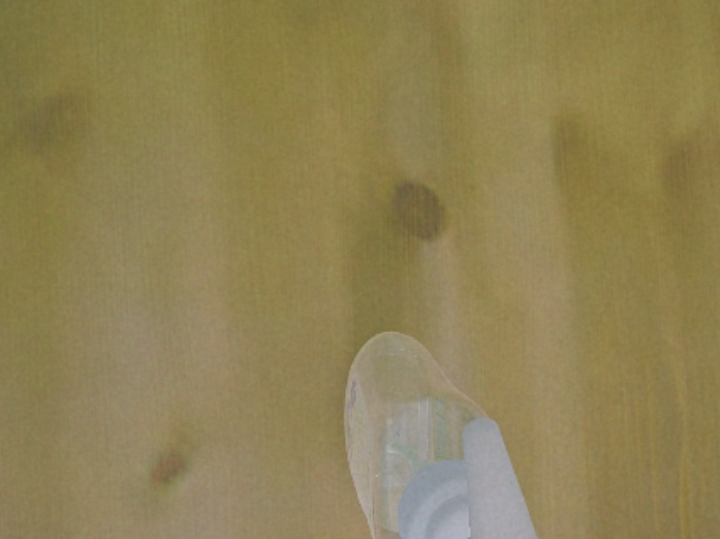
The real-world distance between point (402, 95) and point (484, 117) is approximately 3.6 cm.
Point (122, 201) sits 30.7 cm from the camera.
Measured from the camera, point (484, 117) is 32.0 cm away.
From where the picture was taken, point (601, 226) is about 32.3 cm away.
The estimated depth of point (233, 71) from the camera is 31.2 cm.
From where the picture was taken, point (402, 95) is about 31.7 cm away.
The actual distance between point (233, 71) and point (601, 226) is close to 16.9 cm.
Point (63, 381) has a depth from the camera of 30.3 cm.
